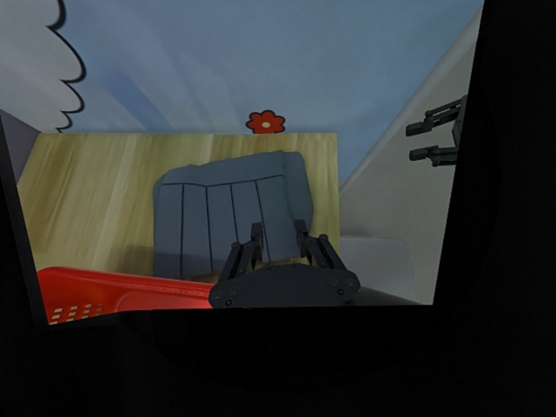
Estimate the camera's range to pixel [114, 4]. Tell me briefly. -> About 0.205 m.
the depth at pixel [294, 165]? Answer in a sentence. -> It's about 0.356 m away.
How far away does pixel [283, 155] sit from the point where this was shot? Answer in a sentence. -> Its depth is about 0.359 m.
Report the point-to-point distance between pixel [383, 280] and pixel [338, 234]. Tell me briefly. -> approx 0.572 m
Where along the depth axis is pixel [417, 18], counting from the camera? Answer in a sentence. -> That's 0.217 m.
